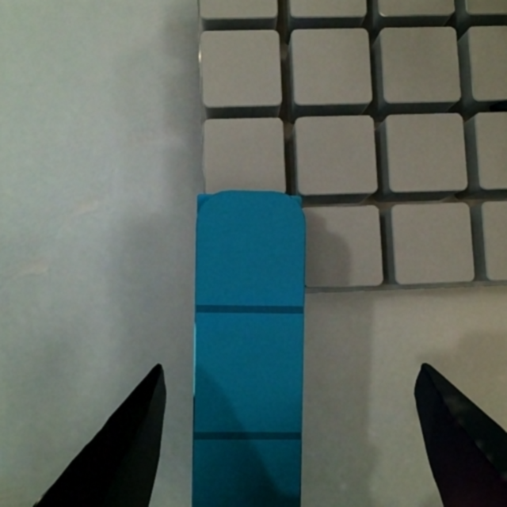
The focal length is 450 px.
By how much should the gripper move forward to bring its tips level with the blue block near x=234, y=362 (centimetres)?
Approx. 0.9 centimeters.

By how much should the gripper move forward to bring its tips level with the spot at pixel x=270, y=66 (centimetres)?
Approx. 9.7 centimeters.

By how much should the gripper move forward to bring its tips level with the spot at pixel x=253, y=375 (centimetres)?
Approx. 0.7 centimeters.

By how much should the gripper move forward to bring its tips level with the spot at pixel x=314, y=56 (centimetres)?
Approx. 10.0 centimeters.

